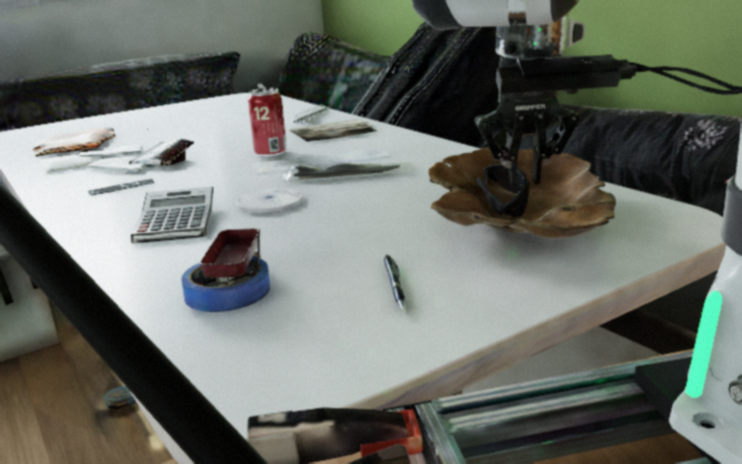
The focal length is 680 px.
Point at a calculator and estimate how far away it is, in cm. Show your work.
Location: (159, 222)
Opposite edges: (139, 218), (211, 211)
Apparent size = √((211 − 139)² + (218 − 211)²) = 72 px
Real size ≈ 10.3 cm
Distance = focal length × real size ÷ apparent size = 680 × 10.3 ÷ 72 = 97.3 cm
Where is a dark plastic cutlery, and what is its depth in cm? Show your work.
Location: (303, 173)
Opposite edges: (282, 173), (415, 169)
Apparent size = √((415 − 282)² + (173 − 169)²) = 133 px
Real size ≈ 22.7 cm
Distance = focal length × real size ÷ apparent size = 680 × 22.7 ÷ 133 = 116.1 cm
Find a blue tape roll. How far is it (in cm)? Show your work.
Location: (196, 288)
Opposite edges: (183, 289), (270, 283)
Apparent size = √((270 − 183)² + (289 − 283)²) = 87 px
Real size ≈ 9.3 cm
Distance = focal length × real size ÷ apparent size = 680 × 9.3 ÷ 87 = 72.7 cm
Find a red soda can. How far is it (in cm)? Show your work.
Location: (271, 136)
Opposite edges: (262, 83), (271, 155)
Apparent size = √((271 − 262)² + (155 − 83)²) = 73 px
Real size ≈ 13.9 cm
Distance = focal length × real size ÷ apparent size = 680 × 13.9 ÷ 73 = 129.5 cm
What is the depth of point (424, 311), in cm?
70.3
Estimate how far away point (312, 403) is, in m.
0.566
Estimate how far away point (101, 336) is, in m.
0.232
